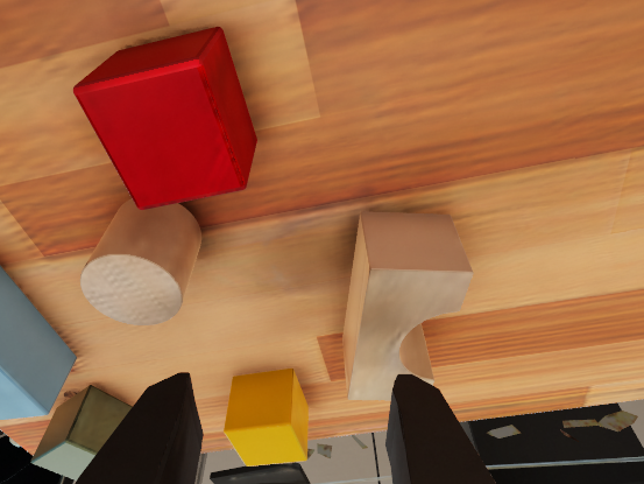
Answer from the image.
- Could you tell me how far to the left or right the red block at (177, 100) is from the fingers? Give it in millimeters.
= left by 23
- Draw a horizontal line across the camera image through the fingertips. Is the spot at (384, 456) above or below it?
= below
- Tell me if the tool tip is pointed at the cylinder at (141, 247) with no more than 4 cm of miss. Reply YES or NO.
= NO
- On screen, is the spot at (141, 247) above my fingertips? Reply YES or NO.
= YES
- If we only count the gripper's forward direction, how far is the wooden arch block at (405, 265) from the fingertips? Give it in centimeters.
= 2.3
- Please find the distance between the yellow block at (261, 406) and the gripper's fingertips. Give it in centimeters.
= 6.9
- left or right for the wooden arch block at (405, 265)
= right
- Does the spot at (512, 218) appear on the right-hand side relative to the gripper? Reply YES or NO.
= YES
